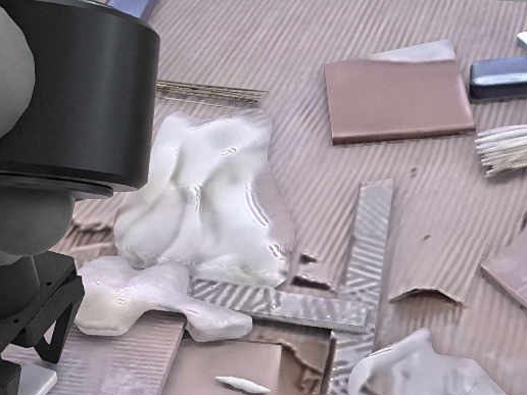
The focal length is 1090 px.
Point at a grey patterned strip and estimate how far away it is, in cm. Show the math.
Position in the image: (224, 296)
Edge pixels: (188, 291), (365, 319)
Apparent size = sqrt((365 - 188)^2 + (319 - 291)^2) = 179 px
Actual size: about 15.6 cm
Distance from the camera = focal length * actual size / apparent size = 1090 * 15.6 / 179 = 95.0 cm
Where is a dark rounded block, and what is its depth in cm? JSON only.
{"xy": [486, 84], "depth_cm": 121.5}
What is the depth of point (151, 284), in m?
0.900
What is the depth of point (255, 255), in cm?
96.0
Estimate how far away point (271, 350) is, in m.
0.904
